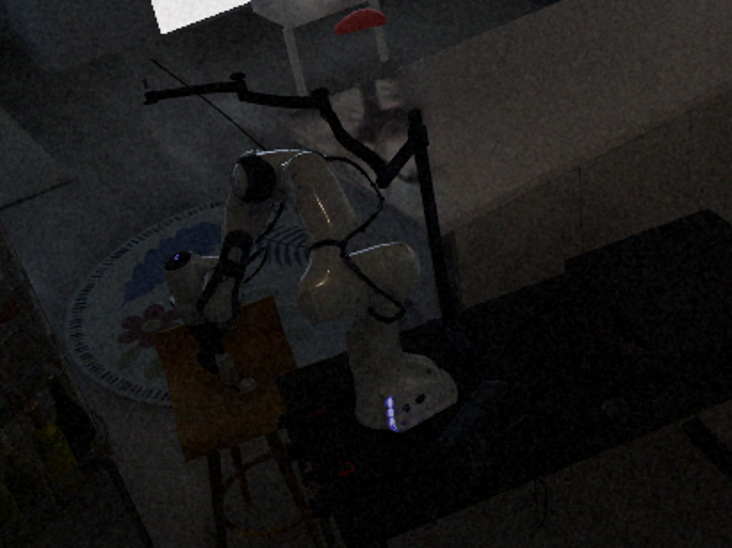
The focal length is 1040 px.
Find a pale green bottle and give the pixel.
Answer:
[25,488]

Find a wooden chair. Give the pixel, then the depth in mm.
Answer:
(205, 419), 2772 mm

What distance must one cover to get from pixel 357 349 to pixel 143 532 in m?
1.225

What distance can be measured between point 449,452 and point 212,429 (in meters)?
1.394

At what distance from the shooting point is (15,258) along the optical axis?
7.894 ft

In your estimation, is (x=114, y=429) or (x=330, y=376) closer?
(x=330, y=376)

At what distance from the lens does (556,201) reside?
2927 mm

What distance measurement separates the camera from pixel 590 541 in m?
2.926

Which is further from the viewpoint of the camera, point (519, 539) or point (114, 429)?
point (114, 429)

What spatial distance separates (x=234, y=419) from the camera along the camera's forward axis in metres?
2.752

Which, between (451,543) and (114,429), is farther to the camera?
(114,429)

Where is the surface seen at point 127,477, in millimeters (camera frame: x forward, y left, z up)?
(3524, 784, -675)

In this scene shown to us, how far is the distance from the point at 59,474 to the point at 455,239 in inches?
44.87

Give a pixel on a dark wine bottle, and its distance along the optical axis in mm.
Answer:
[77, 436], 2547 mm

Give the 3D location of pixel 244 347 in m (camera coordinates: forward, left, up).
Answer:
(2.989, 0.339, -0.210)

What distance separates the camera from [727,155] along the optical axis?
3265mm

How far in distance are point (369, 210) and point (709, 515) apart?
131.7 centimetres

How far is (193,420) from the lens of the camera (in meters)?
2.774

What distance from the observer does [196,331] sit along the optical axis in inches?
101.96

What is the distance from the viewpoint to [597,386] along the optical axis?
88.75 inches
